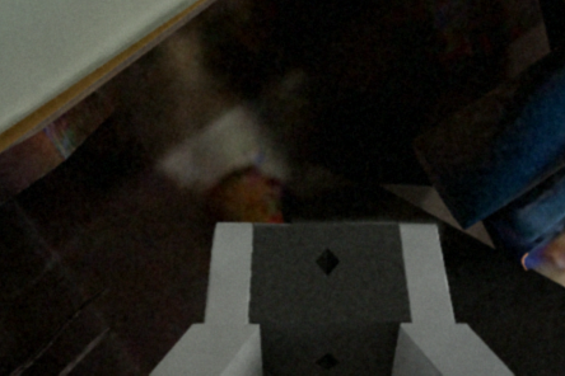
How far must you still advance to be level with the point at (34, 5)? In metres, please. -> 0.14
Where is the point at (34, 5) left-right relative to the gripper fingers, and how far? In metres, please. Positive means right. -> -0.09
